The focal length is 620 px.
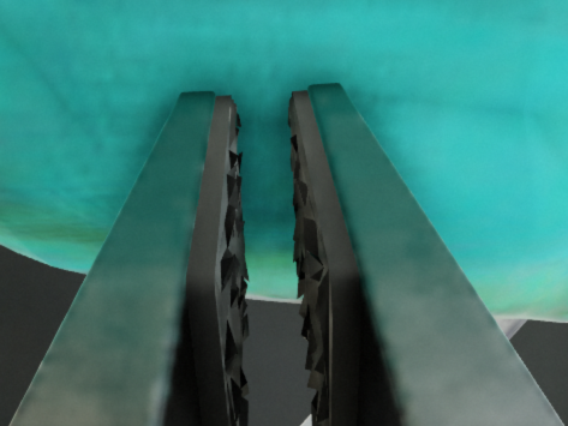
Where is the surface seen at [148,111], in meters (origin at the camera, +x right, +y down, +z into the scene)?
(-0.017, -0.013, 0.081)

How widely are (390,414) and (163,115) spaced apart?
5.8 cm

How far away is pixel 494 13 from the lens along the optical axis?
0.255ft

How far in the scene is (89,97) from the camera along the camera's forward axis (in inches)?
3.17

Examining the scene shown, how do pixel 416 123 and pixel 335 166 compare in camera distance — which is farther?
pixel 416 123

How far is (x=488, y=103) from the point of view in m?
0.08

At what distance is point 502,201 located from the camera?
0.08 m

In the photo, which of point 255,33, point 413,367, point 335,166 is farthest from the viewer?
point 255,33

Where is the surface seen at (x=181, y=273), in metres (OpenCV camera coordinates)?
(-0.007, 0.004, 0.042)

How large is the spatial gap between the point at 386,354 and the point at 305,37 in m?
0.05

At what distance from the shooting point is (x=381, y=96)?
0.271 ft

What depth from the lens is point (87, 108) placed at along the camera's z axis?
0.266 ft

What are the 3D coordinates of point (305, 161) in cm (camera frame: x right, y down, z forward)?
(0.2, -0.5, 6.0)

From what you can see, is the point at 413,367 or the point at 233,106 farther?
the point at 233,106

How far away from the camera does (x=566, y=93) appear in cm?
8.4

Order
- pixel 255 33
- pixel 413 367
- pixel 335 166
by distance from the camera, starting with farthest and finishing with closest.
pixel 255 33 > pixel 335 166 > pixel 413 367

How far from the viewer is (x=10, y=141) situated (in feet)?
0.26

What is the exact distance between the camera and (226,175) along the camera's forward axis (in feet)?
0.20

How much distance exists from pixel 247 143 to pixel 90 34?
0.076 ft

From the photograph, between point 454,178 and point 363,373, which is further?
point 454,178

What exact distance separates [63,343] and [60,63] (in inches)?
2.12

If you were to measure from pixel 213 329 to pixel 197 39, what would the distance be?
0.04m
